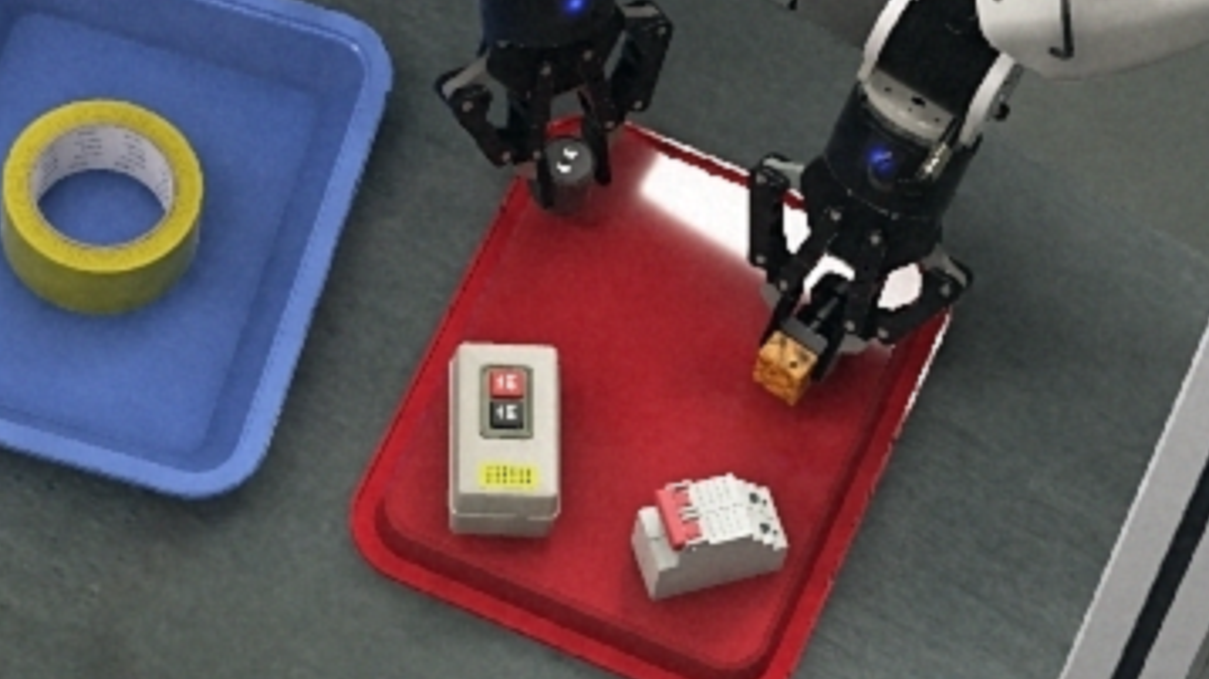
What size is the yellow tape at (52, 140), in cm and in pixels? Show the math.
True size ≈ 11.9 cm
Endpoints: (101, 101), (101, 314)
Size in the image = 314 - 101 = 213 px
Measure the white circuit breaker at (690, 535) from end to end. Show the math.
True size ≈ 8.0 cm
Endpoints: (635, 549), (775, 514)
Size in the image = √((775 - 635)² + (549 - 514)²) = 144 px
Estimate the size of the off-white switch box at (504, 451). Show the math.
True size ≈ 10.3 cm
Endpoints: (504, 344), (504, 532)
Size in the image = 532 - 344 = 188 px
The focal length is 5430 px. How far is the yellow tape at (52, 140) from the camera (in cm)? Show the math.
Depth = focal length · true size / size in the image = 5430 · 11.9 / 213 = 303.4 cm
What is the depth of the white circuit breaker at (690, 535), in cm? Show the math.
Depth = focal length · true size / size in the image = 5430 · 8.0 / 144 = 301.7 cm
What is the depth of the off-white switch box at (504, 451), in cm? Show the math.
Depth = focal length · true size / size in the image = 5430 · 10.3 / 188 = 297.5 cm
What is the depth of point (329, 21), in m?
3.10
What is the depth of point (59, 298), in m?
3.01
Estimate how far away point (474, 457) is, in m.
2.94
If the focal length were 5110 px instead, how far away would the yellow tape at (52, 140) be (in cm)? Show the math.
Depth = focal length · true size / size in the image = 5110 · 11.9 / 213 = 285.5 cm
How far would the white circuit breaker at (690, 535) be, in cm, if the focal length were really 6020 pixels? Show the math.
Depth = focal length · true size / size in the image = 6020 · 8.0 / 144 = 334.4 cm
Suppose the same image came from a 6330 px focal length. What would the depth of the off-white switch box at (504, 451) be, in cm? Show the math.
Depth = focal length · true size / size in the image = 6330 · 10.3 / 188 = 346.8 cm
